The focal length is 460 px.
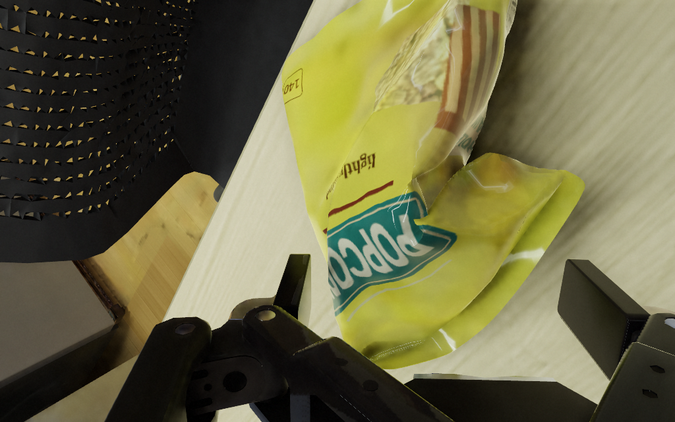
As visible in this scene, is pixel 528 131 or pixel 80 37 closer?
pixel 528 131

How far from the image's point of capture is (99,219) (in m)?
0.469

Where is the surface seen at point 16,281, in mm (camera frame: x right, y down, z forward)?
(-1076, 237, 1523)

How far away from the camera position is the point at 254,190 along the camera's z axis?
0.881ft

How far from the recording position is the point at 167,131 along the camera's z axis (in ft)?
1.831

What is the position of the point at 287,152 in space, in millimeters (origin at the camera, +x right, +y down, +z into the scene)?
(-27, -32, 248)

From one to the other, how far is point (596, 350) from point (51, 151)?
44.3 centimetres

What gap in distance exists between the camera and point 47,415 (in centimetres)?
133.2

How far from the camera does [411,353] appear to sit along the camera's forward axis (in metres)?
0.183

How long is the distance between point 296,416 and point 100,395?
1.626 meters

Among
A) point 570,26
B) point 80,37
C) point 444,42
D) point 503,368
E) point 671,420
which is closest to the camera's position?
point 671,420

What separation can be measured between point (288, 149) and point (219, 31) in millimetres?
394

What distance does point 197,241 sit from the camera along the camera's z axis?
4.616 feet

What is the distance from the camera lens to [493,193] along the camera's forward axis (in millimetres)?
143

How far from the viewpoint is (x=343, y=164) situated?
6.12 inches

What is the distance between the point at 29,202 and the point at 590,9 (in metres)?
0.447

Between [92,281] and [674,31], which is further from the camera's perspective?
[92,281]
